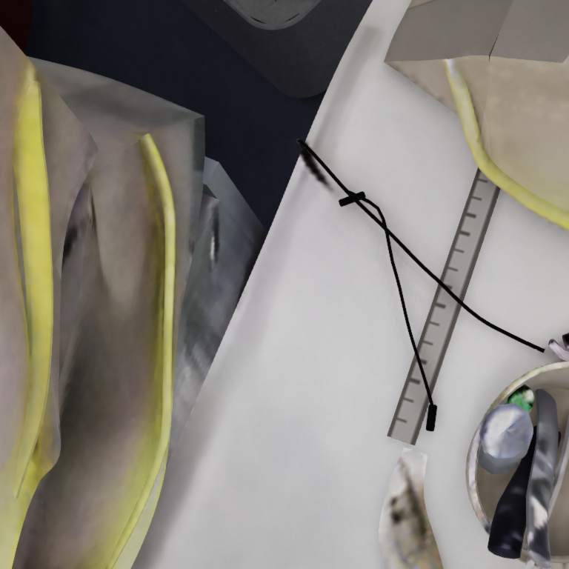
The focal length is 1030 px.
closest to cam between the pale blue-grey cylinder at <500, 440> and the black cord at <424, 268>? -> The pale blue-grey cylinder
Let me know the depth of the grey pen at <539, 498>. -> 466 mm
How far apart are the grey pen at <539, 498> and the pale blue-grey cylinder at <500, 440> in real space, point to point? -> 37 mm
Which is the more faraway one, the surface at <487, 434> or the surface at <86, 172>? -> The surface at <487, 434>
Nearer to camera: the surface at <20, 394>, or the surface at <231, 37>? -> The surface at <20, 394>
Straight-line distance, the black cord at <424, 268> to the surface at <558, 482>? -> 145 mm
